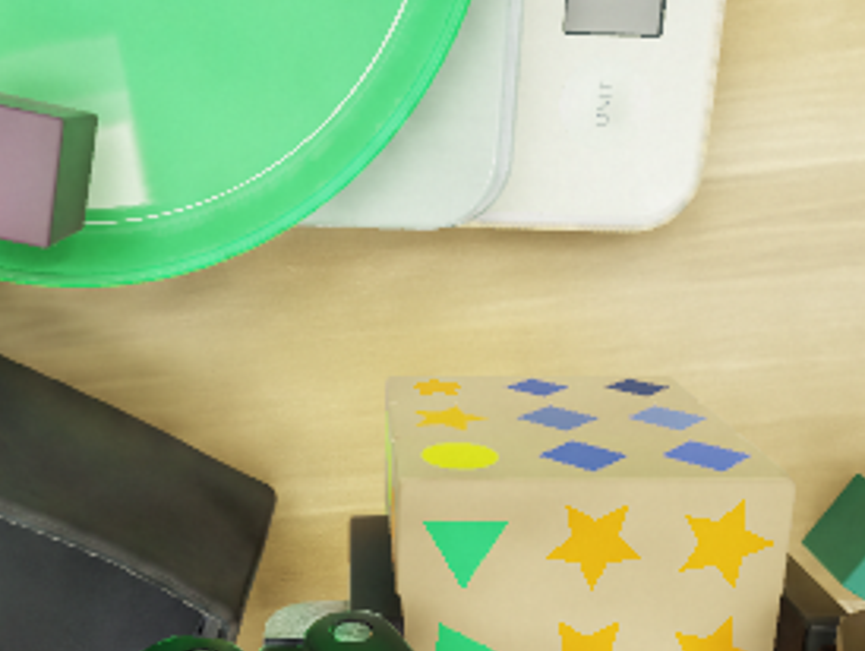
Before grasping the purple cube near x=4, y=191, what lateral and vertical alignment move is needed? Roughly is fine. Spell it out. Ten centimetres to the left, six centimetres up.
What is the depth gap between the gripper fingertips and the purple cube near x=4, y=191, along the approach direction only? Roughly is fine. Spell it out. Three centimetres.
